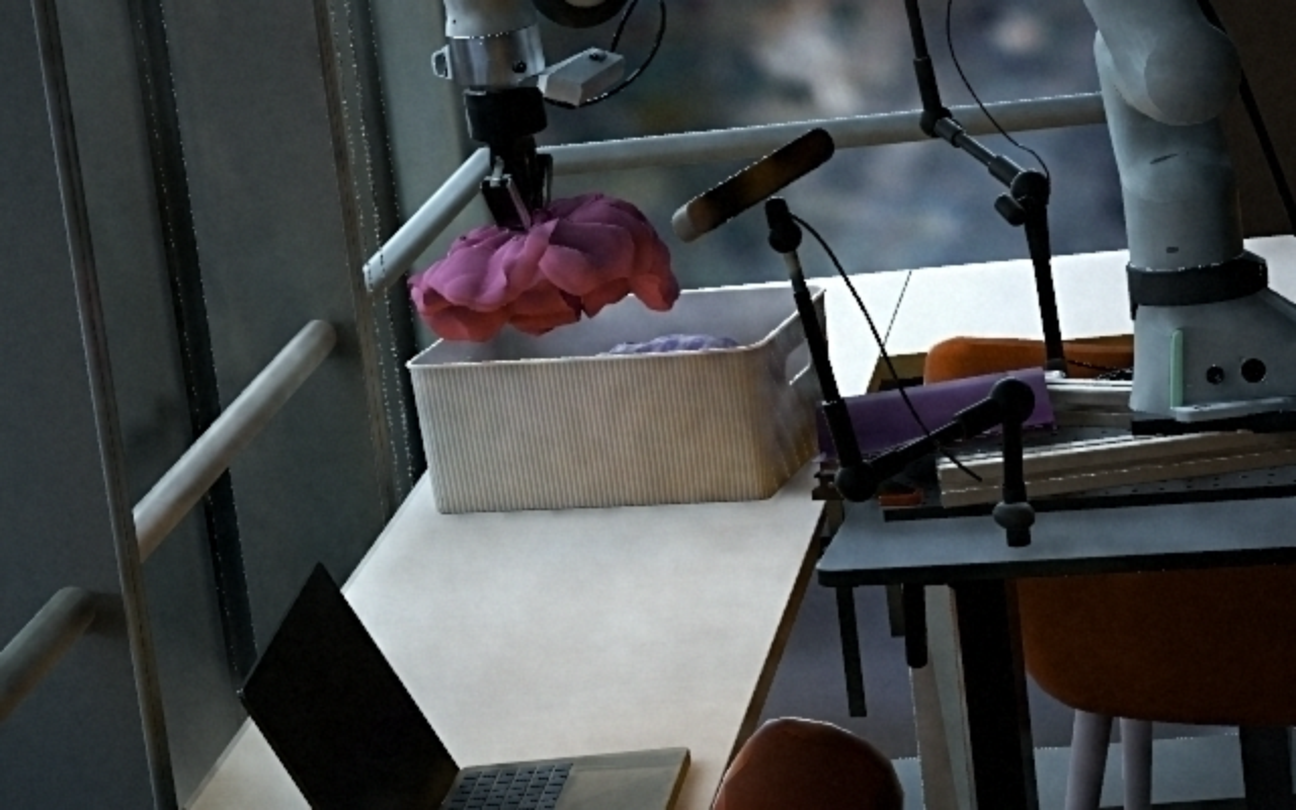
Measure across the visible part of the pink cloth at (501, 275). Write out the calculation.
Physical span ~ 24.7 cm
Edge pixels: (411, 293), (665, 244)
Apparent span = sqrt((665 - 411)**2 + (293 - 244)**2) = 259 px
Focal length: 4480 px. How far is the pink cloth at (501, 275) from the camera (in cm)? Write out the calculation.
Depth = focal length * physical span / apparent span = 4480 * 24.7 / 259 = 427.2 cm
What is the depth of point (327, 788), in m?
3.388
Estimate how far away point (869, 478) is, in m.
3.866
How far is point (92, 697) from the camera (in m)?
3.763
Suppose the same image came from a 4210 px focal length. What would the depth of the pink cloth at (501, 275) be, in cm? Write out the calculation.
Depth = focal length * physical span / apparent span = 4210 * 24.7 / 259 = 401.5 cm
